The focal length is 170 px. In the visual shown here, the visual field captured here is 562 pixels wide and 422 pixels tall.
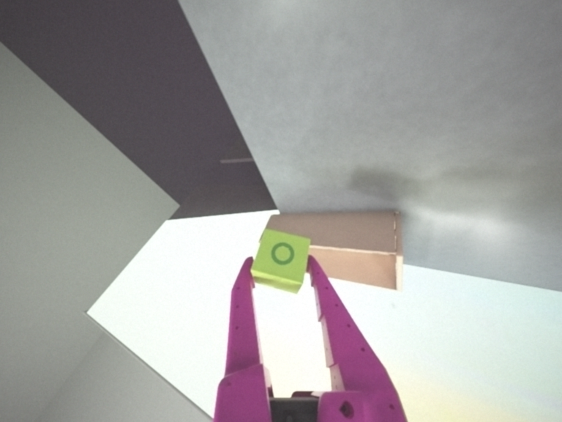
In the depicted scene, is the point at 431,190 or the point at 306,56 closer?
the point at 306,56

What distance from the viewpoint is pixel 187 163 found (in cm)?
152.0

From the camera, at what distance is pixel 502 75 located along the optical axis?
0.087 metres

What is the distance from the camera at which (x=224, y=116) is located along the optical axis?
1023 mm

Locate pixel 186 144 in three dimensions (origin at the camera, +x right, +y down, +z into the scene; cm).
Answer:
(-74.1, -51.8, 133.6)

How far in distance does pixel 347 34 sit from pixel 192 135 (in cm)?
140.3

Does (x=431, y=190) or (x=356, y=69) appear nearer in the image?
(x=356, y=69)

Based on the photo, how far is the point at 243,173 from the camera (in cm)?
137.6

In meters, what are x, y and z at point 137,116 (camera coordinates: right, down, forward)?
(-1.068, -0.704, 1.270)

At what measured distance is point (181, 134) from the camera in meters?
1.264

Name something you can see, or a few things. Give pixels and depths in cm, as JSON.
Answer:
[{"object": "green cube", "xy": [286, 253], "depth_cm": 10.5}]

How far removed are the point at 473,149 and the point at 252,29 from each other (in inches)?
6.42

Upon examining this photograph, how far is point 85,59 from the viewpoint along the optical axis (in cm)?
103.7

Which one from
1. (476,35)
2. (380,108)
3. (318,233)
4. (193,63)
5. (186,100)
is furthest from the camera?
(186,100)

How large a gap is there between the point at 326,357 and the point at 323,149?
5.71 inches

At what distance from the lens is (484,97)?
9.5 cm

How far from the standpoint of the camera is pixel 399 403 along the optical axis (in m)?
0.061

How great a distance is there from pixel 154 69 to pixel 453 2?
4.433 ft
